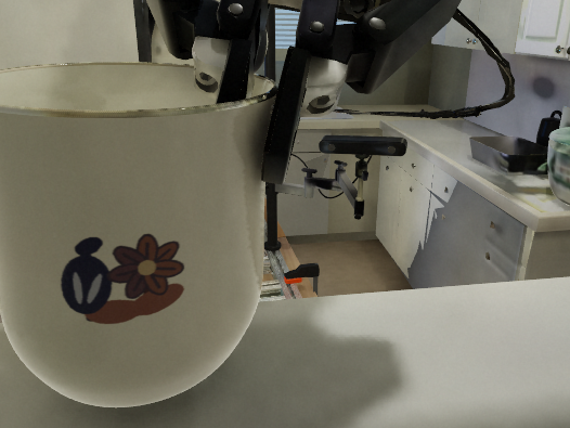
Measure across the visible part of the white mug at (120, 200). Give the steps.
True span: about 12.0 cm
Edges: (120, 61), (120, 407)
Span in pixels = 407 - 61 = 346 px
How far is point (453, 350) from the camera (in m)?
0.196
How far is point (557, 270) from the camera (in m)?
1.723
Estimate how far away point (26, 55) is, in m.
0.290
